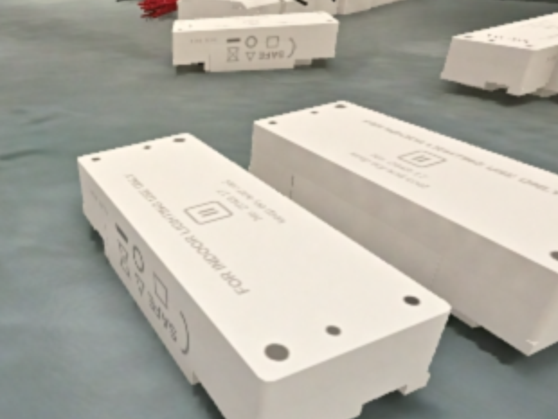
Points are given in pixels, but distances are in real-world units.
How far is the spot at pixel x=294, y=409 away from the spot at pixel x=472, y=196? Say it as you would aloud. Seventy-one millimetres.
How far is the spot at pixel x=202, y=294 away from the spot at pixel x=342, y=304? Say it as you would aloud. Twenty-four millimetres.
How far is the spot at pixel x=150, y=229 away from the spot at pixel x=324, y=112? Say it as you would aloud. Eighty-nine millimetres.
